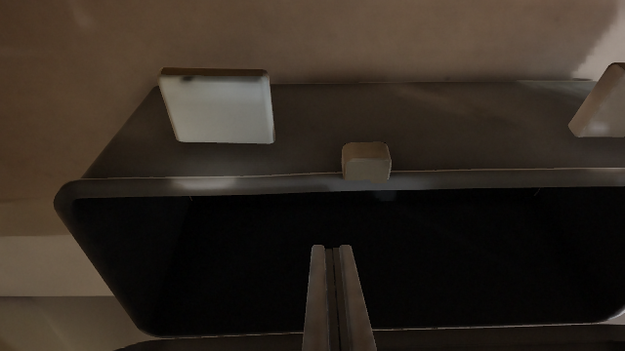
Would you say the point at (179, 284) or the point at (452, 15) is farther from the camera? The point at (179, 284).
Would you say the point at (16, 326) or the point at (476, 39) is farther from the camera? The point at (16, 326).
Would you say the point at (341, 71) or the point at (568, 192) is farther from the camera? The point at (568, 192).
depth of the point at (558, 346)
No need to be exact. About 26 centimeters.
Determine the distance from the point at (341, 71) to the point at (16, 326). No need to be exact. About 41 centimeters.
